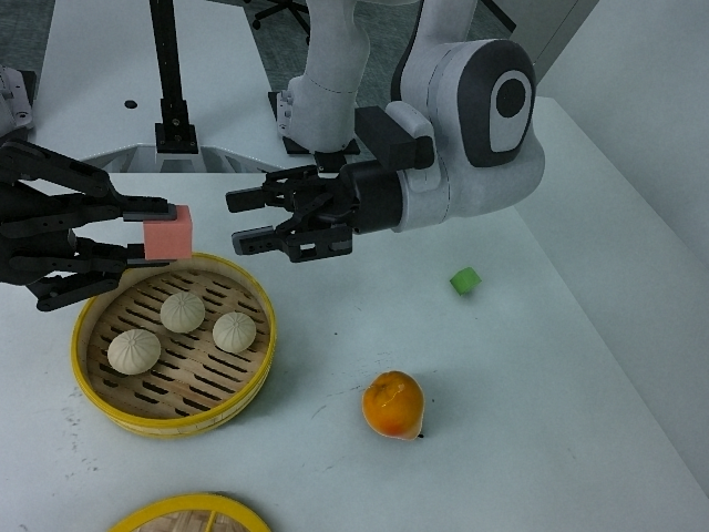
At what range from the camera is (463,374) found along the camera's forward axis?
573 millimetres

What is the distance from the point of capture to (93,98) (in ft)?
2.255

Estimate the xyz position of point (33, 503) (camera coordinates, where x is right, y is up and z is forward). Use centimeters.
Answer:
(-31.7, -23.5, 35.3)

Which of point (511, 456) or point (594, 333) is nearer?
point (511, 456)

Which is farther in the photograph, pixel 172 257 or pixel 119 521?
pixel 119 521

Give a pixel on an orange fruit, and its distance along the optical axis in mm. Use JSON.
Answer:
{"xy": [388, 402], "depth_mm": 439}

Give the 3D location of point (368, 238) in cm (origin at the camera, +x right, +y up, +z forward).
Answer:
(2.6, 5.1, 67.3)

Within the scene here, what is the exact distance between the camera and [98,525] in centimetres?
35.7

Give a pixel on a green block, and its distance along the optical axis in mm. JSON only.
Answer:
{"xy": [460, 278], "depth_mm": 648}

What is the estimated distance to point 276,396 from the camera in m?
0.473

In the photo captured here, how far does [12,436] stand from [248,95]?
2.437 feet

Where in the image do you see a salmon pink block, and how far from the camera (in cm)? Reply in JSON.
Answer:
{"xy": [176, 234], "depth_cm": 29.4}

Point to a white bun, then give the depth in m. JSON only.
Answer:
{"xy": [130, 351], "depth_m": 0.391}

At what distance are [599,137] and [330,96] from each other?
40.48 inches

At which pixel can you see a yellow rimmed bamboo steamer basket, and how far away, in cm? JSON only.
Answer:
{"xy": [222, 270], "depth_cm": 50.6}

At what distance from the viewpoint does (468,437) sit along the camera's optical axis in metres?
0.518

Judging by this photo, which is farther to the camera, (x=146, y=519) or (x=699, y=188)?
(x=699, y=188)

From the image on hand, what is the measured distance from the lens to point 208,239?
57.2cm

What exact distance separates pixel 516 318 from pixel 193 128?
2.390 ft

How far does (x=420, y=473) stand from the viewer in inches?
18.57

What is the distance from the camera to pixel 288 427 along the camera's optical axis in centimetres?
45.6

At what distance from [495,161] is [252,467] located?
435 millimetres
